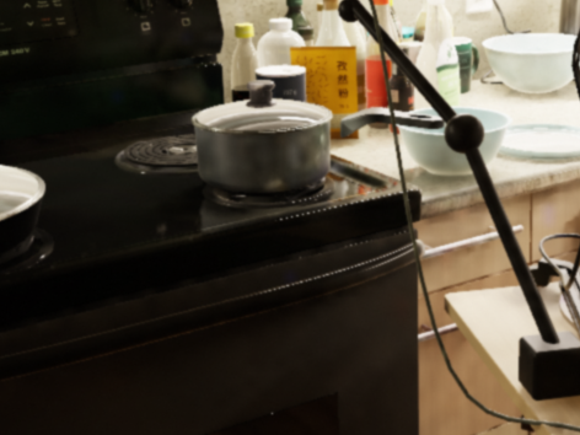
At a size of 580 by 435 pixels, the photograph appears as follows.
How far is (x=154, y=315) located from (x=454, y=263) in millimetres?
584

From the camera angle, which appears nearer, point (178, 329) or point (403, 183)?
point (403, 183)

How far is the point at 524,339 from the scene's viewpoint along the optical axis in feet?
3.870

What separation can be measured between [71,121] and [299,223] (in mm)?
588

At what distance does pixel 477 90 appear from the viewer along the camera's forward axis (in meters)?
2.334

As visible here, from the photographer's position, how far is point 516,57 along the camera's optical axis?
221.2cm

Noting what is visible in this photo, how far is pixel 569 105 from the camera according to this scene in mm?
2176

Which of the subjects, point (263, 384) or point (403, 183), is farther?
point (263, 384)

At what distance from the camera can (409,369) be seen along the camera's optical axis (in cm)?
159.4

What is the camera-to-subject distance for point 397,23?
2124 mm

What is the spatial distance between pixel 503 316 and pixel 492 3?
1176 mm

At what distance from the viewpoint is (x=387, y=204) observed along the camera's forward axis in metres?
1.500

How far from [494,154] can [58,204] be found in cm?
66.7

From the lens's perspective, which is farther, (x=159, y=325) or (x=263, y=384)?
(x=263, y=384)

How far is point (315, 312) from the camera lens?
1.482 m

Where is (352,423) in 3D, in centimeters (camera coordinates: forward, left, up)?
(156.4, -8.6, -28.4)

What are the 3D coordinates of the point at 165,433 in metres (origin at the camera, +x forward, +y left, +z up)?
(1.410, 0.155, -0.268)
